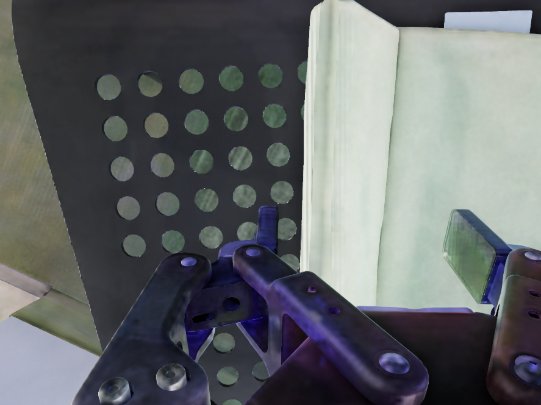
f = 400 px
(1) What is the current distance between the fingertips and the spot at (397, 31)? Report lengths in metres. Answer in JSON.
Solution: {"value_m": 0.107}
(2) Measure how far the spot at (166, 29) is from the gripper's fingertips. Report lengths in metres. Answer in JSON.
Solution: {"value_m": 0.149}
(3) My fingers vs the spot at (110, 209): how far apart, left to right? Report lengths in metres. Answer in JSON. Positive means left.
Solution: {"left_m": 0.131}
(4) Suppose you drive the end effector forward by 0.04m. Would you still come up short of the spot at (110, 209)? Answer in JSON.
Solution: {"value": true}
